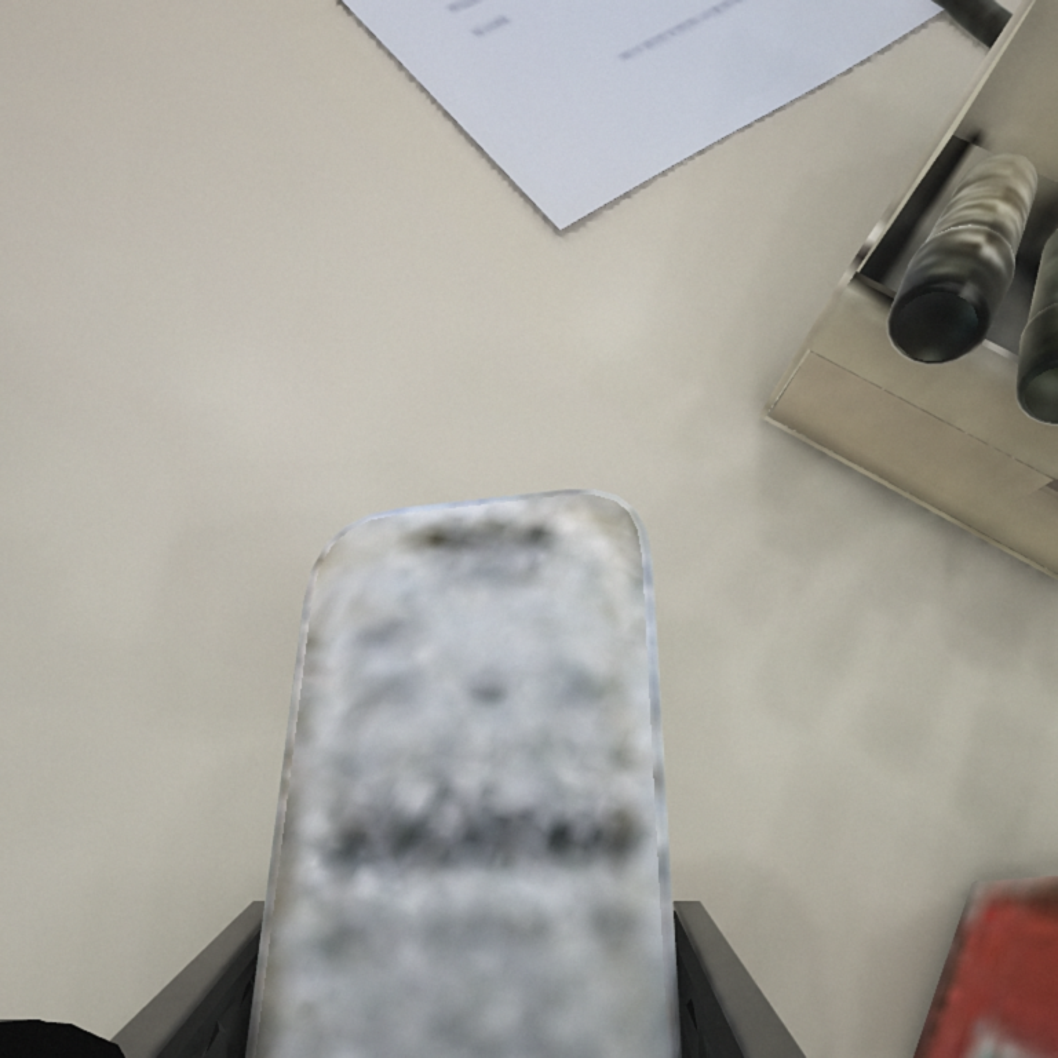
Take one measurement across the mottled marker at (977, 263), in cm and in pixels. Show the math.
Physical size ≈ 2.0 cm
Opposite edges: (927, 239), (1012, 280)
Size in the image = √((1012 − 927)² + (280 − 239)²) = 94 px
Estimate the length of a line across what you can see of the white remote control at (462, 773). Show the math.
Physical size ≈ 5.0 cm
Opposite edges: (281, 773), (665, 773)
Size in the image = 665 − 281 = 384 px
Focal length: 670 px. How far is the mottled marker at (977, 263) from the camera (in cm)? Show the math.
Depth = focal length × physical size / size in the image = 670 × 2.0 / 94 = 14.3 cm
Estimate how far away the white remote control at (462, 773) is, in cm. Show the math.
Depth = focal length × physical size / size in the image = 670 × 5.0 / 384 = 8.7 cm
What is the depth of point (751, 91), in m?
0.281
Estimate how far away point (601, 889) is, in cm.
8.2
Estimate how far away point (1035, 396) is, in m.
0.139
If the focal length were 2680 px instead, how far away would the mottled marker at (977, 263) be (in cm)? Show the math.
Depth = focal length × physical size / size in the image = 2680 × 2.0 / 94 = 57.0 cm
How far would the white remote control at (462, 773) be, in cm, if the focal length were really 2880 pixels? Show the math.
Depth = focal length × physical size / size in the image = 2880 × 5.0 / 384 = 37.5 cm
